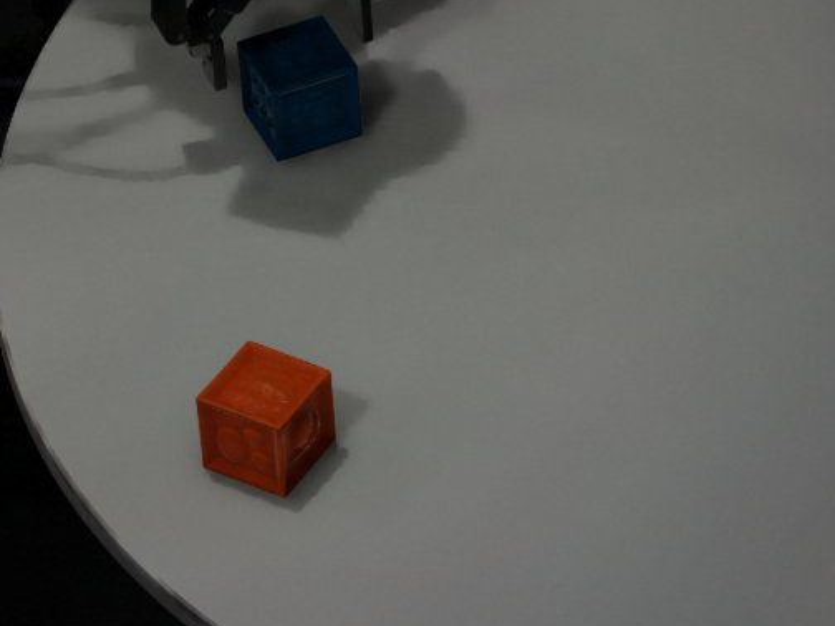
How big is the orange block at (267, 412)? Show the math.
Physical span ~ 7.4 cm
Opposite edges: (242, 481), (289, 354)
Span in the image = sqrt((289 - 242)**2 + (481 - 354)**2) = 135 px
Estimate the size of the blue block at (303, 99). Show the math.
Physical span ~ 7.4 cm
Opposite edges: (281, 27), (319, 148)
Span in the image = sqrt((319 - 281)**2 + (148 - 27)**2) = 127 px
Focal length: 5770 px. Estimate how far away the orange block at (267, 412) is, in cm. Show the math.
Depth = focal length * physical span / span in the image = 5770 * 7.4 / 135 = 316.3 cm
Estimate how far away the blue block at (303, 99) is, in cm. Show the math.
Depth = focal length * physical span / span in the image = 5770 * 7.4 / 127 = 336.2 cm
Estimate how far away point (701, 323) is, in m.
3.275
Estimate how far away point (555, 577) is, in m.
3.117
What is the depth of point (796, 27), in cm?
348.1
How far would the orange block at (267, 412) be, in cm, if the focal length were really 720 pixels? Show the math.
Depth = focal length * physical span / span in the image = 720 * 7.4 / 135 = 39.5 cm
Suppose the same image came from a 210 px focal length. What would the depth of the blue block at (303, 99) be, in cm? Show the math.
Depth = focal length * physical span / span in the image = 210 * 7.4 / 127 = 12.2 cm
